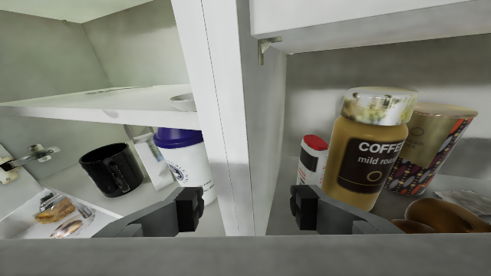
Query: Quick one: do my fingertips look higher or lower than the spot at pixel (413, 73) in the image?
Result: Lower
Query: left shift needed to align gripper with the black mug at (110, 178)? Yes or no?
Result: Yes
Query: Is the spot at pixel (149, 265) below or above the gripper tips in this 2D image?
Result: Below
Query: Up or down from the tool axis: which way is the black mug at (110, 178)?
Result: Down
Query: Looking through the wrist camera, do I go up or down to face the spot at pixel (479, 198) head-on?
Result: Down
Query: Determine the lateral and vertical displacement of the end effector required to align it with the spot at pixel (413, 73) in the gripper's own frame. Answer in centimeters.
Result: 28.0 cm right, 12.2 cm up
